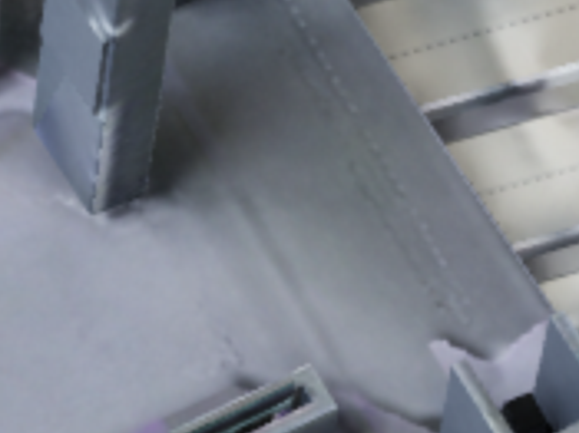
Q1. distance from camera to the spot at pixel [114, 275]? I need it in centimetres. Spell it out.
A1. One hundred twenty-two centimetres

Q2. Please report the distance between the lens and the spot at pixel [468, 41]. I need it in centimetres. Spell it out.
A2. One hundred twenty-six centimetres

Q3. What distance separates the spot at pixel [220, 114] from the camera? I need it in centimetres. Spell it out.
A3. One hundred twenty-five centimetres

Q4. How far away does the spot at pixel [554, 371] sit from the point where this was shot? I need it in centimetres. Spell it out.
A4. One hundred twenty centimetres

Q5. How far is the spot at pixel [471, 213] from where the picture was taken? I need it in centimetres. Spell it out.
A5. One hundred twenty-four centimetres

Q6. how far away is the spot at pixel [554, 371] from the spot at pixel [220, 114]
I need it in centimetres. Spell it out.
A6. Eleven centimetres

